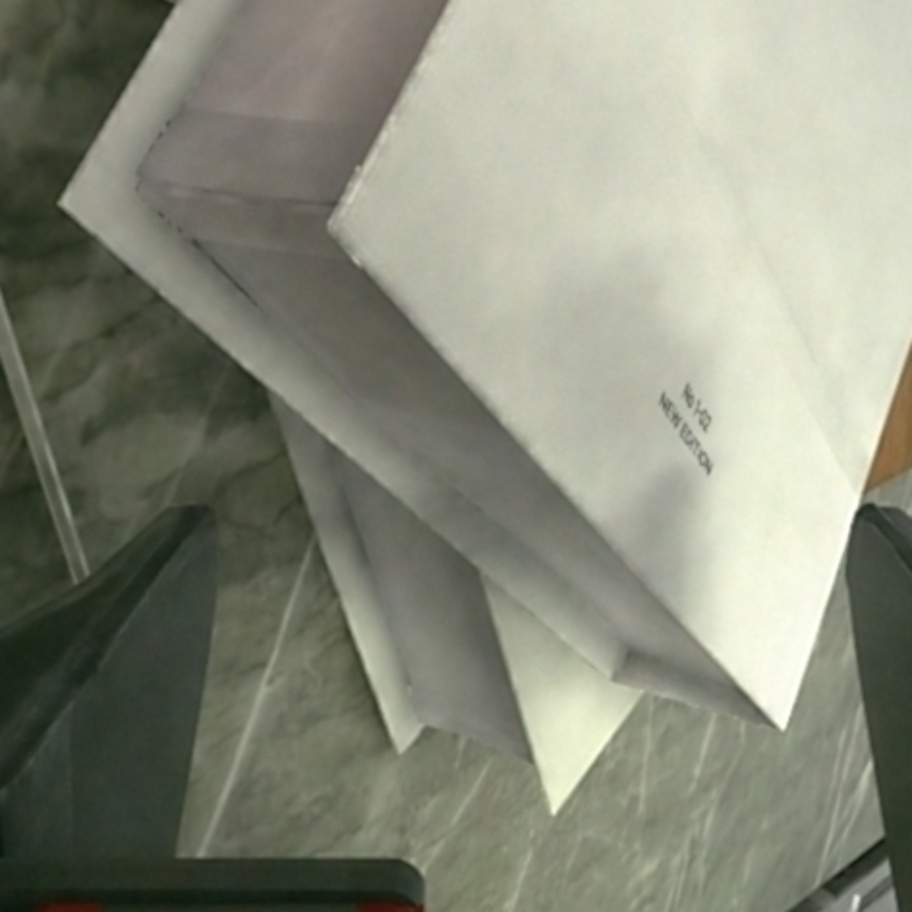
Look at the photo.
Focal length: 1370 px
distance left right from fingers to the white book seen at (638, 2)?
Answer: Right 14 mm
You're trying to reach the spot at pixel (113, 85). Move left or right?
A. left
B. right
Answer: A
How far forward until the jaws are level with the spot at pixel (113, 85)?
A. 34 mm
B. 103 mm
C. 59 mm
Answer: C
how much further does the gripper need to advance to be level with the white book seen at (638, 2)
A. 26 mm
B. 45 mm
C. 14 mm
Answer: C
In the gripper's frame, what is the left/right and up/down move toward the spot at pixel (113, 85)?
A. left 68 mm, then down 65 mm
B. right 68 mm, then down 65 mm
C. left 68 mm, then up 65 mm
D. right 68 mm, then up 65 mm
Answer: C
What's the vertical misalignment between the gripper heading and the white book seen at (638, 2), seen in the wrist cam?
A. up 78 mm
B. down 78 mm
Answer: A
